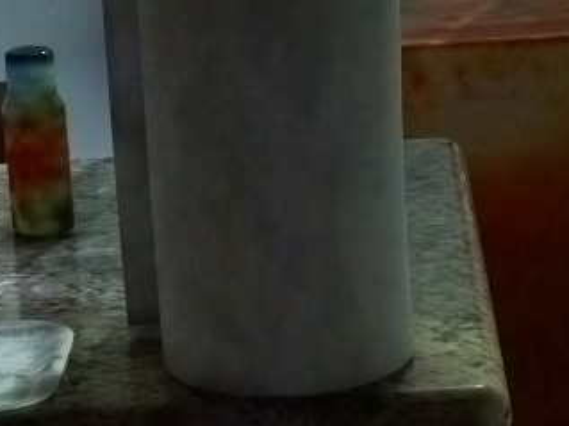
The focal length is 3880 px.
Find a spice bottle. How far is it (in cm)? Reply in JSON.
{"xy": [40, 95], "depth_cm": 229.1}
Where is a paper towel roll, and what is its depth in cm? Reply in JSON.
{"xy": [247, 202], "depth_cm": 196.9}
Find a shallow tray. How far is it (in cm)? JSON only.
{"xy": [8, 352], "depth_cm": 209.9}
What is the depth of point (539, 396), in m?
2.918
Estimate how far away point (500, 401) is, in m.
1.998
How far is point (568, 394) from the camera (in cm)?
291.6
